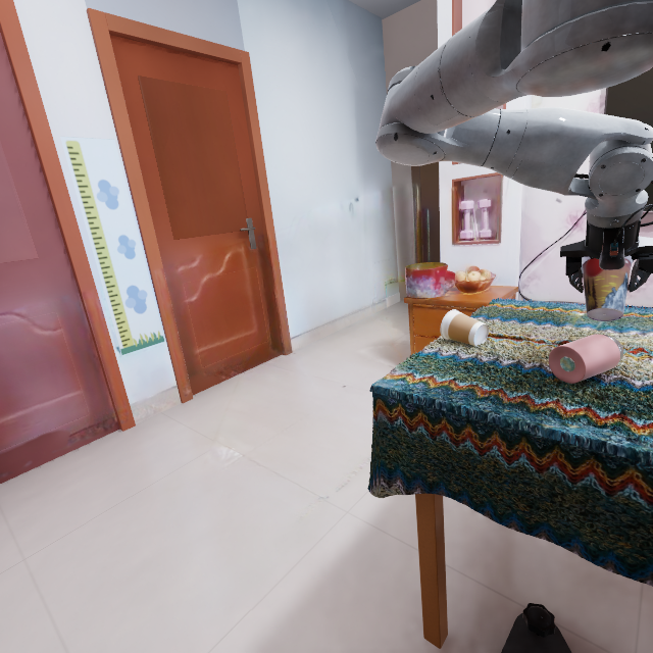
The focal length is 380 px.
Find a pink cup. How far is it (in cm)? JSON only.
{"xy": [604, 357], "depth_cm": 64.1}
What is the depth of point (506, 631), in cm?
93.4
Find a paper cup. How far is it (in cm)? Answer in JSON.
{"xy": [457, 327], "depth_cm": 87.3}
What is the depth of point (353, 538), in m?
1.25
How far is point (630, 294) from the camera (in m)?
1.99
